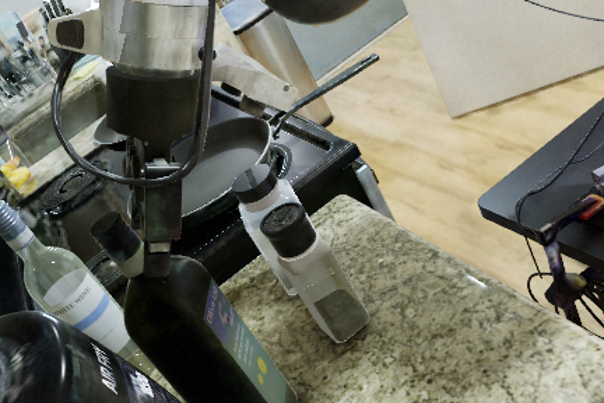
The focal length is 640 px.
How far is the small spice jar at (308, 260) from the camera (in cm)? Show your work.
Real span ≈ 17.6 cm
Edges: (274, 208), (355, 333)
Apparent span = √((355 - 274)² + (333 - 208)²) = 149 px
Distance from the camera = focal length · real span / apparent span = 640 · 17.6 / 149 = 75.6 cm
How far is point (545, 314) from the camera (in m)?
0.63
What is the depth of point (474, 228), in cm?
214.9
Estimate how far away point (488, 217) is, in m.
0.97
